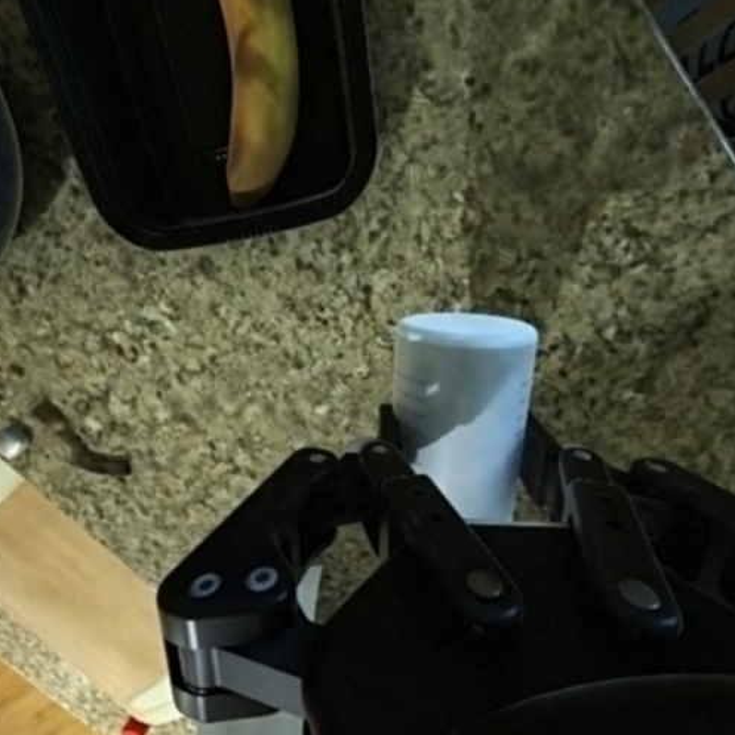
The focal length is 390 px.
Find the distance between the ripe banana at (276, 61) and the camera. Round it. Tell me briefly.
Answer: About 0.18 m from the camera.
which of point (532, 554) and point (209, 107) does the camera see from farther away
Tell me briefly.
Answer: Point (209, 107) sits farther back.
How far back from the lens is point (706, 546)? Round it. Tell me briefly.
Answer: I'd say 0.10 m.
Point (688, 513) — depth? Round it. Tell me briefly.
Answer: The depth is 0.11 m.
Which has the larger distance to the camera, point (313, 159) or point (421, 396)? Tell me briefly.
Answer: That's point (313, 159).
